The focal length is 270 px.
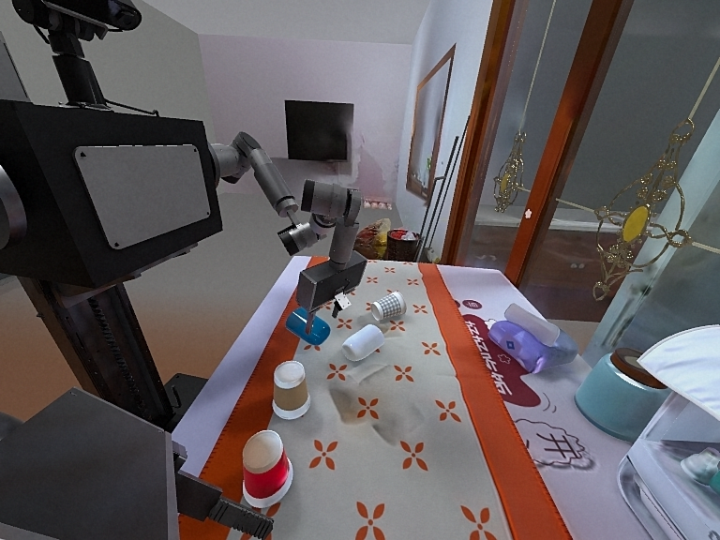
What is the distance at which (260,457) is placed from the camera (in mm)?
372

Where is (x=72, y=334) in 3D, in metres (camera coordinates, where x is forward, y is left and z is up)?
(0.577, 0.623, -0.139)

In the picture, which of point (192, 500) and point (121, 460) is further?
point (192, 500)

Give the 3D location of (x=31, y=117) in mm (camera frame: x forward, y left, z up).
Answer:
(297, 367, 170)

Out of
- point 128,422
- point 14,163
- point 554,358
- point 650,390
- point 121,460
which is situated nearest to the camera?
point 121,460

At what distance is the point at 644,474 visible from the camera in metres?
0.37

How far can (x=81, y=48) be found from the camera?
1.273ft

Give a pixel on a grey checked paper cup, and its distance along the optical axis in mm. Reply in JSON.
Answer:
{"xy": [384, 307], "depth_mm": 762}

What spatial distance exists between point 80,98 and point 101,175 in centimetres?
14.3

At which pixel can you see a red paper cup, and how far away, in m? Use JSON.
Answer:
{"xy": [266, 474], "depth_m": 0.363}

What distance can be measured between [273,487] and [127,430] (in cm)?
28.7

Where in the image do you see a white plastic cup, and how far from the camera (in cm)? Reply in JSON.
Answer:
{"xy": [353, 351], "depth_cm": 60.6}

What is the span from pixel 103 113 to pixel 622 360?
92.4cm

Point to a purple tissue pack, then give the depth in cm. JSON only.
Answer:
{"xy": [556, 348], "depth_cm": 63.1}

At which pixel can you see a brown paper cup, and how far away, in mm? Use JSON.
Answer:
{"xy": [290, 378], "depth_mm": 489}

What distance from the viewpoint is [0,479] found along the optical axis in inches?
3.46

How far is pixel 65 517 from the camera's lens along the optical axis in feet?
0.29

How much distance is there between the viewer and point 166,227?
1.567 ft

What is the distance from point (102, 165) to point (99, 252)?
0.12m

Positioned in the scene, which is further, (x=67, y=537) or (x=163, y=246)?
(x=163, y=246)

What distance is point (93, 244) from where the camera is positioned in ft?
1.22

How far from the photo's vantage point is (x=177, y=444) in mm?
212
